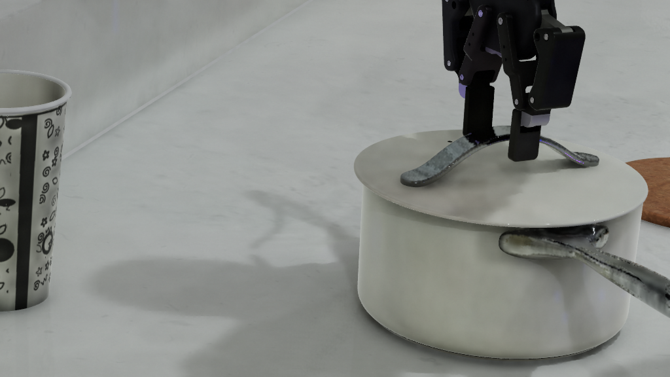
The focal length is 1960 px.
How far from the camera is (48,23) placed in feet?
5.444

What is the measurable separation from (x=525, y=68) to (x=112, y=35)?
1.809 feet

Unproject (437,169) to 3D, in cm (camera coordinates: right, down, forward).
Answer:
(7.2, -1.4, 137.6)

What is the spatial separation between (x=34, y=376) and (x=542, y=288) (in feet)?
1.143

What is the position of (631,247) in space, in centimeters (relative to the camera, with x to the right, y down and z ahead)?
(21.0, 4.2, 138.9)

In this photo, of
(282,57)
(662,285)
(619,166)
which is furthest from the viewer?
(282,57)

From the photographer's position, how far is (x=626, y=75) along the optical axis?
2104 millimetres

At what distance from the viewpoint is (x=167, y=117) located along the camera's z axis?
1.862m

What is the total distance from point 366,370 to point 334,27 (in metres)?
0.936

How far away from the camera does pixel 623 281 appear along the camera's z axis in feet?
3.991

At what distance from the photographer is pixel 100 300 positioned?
1428 mm

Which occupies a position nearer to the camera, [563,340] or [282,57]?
[563,340]

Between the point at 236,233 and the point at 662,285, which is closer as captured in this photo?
the point at 662,285

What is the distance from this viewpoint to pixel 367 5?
91.86 inches

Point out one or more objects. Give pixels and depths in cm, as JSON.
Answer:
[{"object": "pot lid", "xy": [399, 166], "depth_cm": 140.9}]

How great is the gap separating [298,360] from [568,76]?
0.269 metres

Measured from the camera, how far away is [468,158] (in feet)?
4.708

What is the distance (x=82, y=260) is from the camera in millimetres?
1500
